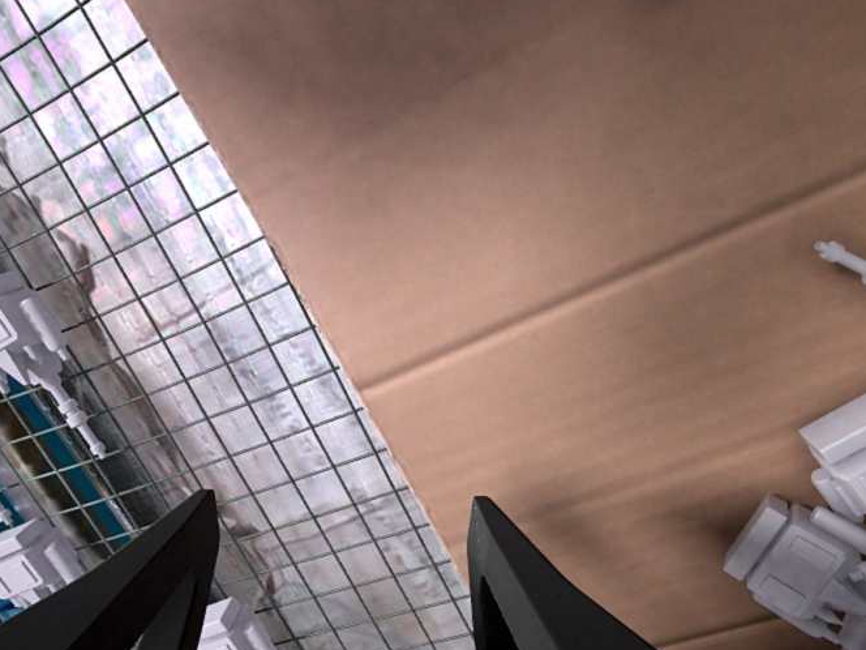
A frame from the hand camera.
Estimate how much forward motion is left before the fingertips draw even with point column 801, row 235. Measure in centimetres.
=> Roughly 5.4 cm.
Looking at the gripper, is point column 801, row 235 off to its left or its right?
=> Hmm, right.
